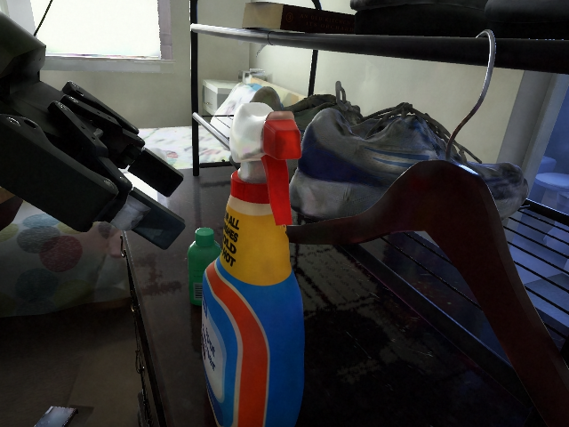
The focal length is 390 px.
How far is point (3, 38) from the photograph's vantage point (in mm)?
194

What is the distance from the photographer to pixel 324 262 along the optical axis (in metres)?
0.593

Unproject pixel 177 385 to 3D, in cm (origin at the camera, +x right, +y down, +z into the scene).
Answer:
(-10.3, 16.6, 37.2)

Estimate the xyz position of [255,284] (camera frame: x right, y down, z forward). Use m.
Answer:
(-0.020, 0.049, 0.269)

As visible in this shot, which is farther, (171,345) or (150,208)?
(171,345)

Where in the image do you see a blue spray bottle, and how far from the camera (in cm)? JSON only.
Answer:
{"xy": [251, 273], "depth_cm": 26.8}

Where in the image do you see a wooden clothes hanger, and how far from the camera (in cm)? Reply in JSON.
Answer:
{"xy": [468, 222], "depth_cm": 21.7}

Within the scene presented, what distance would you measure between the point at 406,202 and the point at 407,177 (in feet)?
0.054

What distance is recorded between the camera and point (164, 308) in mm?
474

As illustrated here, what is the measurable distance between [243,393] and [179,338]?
171 millimetres

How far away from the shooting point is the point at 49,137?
20.3 cm

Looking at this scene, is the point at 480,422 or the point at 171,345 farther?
the point at 171,345

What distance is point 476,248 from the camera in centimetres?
21.5

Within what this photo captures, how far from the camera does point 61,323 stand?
1539mm

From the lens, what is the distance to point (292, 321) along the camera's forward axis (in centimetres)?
28.2

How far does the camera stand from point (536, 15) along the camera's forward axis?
195 mm

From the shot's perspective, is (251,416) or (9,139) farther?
(251,416)

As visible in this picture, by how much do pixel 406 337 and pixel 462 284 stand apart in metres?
0.166

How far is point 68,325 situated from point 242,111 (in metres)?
1.612

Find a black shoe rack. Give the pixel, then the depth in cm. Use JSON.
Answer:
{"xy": [443, 49], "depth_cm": 23.4}
